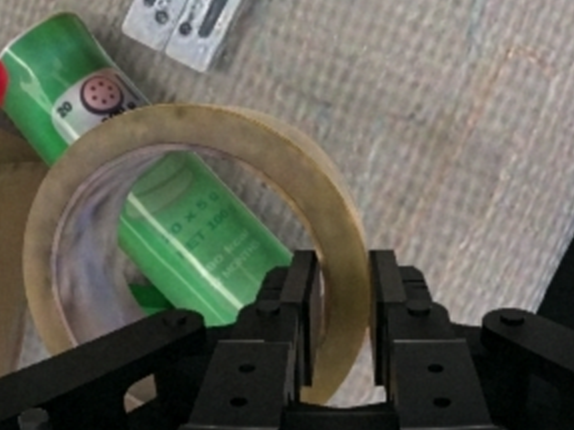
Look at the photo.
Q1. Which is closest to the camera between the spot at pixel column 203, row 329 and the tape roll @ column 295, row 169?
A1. the spot at pixel column 203, row 329

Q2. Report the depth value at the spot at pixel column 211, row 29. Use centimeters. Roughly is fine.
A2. About 31 centimeters.

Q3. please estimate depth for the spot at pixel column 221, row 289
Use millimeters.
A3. Roughly 284 millimeters from the viewpoint.

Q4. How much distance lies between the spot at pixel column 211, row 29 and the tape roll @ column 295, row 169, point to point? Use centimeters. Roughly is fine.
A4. Roughly 20 centimeters.

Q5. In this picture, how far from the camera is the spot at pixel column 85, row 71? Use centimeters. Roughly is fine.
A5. It's about 28 centimeters away.

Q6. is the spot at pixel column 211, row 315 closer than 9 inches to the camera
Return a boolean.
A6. False

